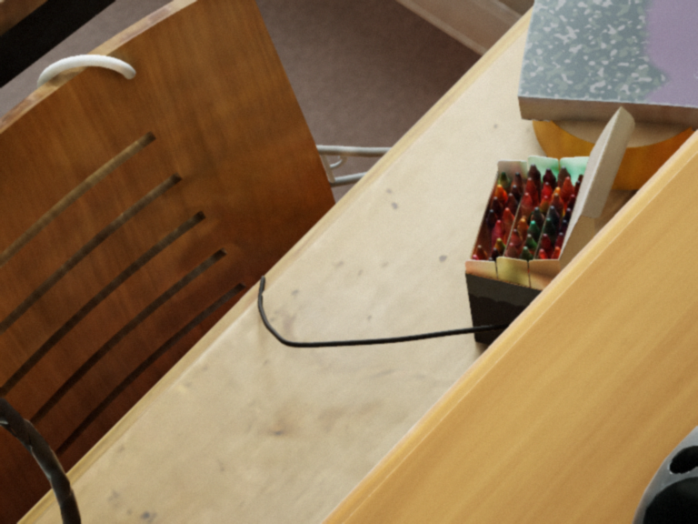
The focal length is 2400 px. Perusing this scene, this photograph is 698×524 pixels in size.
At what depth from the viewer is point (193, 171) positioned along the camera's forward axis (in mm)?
1622

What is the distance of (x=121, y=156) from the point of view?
1588 millimetres

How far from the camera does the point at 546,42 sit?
1.474 metres

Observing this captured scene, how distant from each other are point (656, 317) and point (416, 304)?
0.512 metres

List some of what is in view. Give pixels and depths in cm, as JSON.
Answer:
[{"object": "white coat hanger", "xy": [344, 181], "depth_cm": 173.3}]

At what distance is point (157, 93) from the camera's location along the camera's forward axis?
156.8 centimetres

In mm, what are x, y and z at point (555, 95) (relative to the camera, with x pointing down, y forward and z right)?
(-100, 1453, 125)

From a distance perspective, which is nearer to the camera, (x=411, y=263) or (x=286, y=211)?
(x=411, y=263)

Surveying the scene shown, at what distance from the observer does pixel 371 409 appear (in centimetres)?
144.0

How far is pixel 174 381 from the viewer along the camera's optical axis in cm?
146.8

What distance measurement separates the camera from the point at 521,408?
95.5cm

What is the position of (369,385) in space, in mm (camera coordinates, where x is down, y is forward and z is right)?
(74, 1449, 12)

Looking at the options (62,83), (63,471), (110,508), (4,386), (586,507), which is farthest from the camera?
(4,386)

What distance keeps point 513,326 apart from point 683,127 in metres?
0.509

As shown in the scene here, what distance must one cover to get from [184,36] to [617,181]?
0.296 meters

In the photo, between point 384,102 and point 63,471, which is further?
point 384,102

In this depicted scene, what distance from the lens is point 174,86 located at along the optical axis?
157.2 cm

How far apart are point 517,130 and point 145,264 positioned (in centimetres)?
28.5
